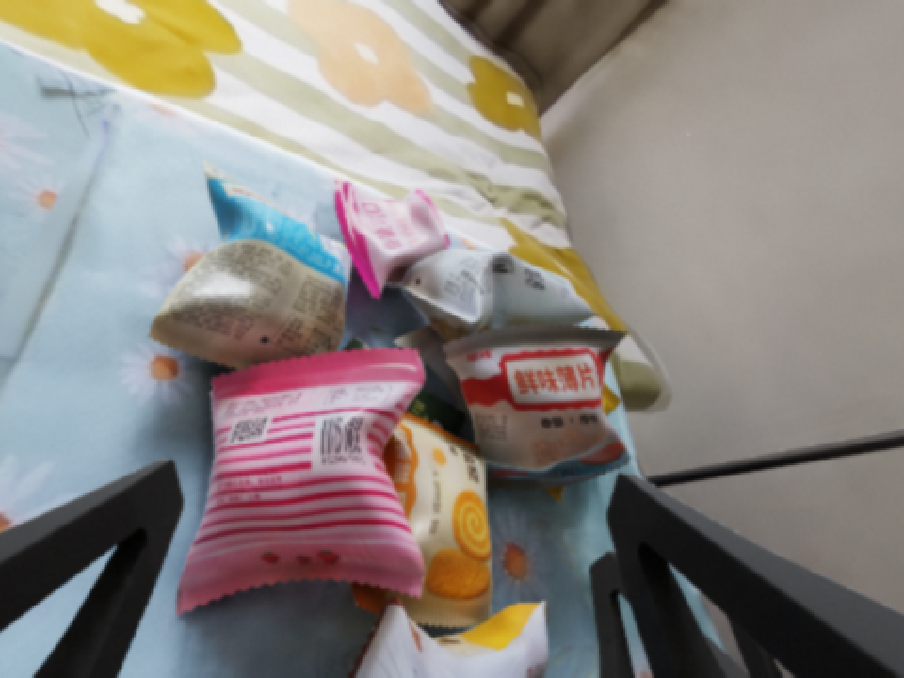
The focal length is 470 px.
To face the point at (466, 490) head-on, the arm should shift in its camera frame down.
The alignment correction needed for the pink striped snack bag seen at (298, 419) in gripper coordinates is 1.9 inches to the left and 1.9 inches down.
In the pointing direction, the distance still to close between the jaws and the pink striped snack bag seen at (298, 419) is 3.7 inches.
